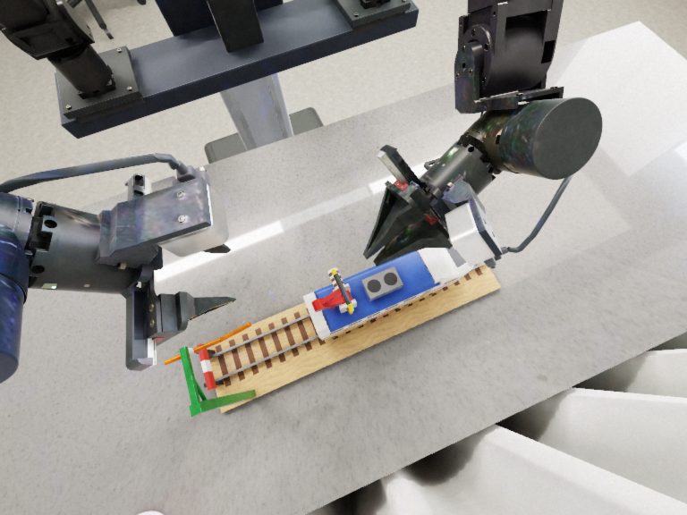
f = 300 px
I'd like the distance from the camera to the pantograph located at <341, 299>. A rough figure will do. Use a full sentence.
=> From the lens, the pantograph located at <341, 299> is about 38 centimetres away.
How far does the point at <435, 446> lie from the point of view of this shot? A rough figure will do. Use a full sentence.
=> From where the picture was taken, the point at <435, 446> is about 43 centimetres away.
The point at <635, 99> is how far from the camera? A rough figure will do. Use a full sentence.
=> The point at <635, 99> sits 64 centimetres from the camera.
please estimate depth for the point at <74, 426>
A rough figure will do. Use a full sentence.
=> The scene depth at the point at <74, 426> is 45 centimetres.
